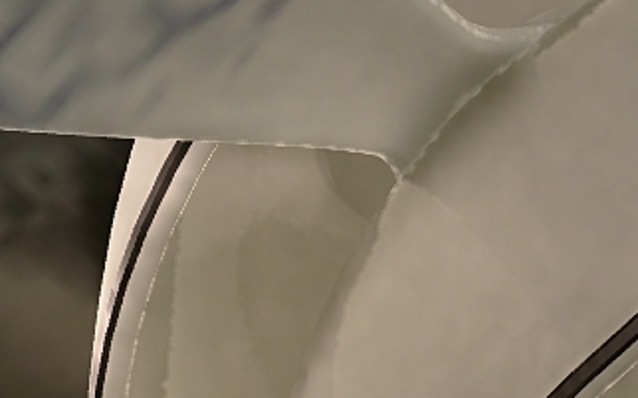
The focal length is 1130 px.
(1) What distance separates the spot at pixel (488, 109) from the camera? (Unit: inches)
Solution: 3.2
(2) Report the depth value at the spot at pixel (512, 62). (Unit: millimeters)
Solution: 87
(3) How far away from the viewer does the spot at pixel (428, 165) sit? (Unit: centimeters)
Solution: 8.4
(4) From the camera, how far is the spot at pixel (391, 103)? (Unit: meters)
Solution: 0.075
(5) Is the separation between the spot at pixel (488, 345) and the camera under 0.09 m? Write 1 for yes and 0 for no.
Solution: 1
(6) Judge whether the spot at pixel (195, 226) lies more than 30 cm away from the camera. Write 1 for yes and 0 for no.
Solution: 0
